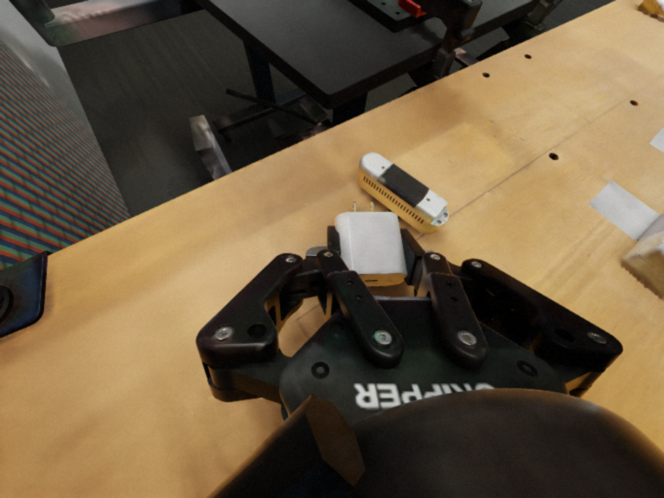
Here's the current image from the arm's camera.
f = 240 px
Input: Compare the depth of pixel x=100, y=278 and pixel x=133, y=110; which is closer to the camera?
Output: Pixel x=100, y=278.
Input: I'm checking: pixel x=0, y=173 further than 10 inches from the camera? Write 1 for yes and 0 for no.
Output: 1
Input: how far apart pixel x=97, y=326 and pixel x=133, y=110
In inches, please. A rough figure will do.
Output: 65 inches.
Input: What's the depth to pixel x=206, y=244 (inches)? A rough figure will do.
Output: 7 inches.
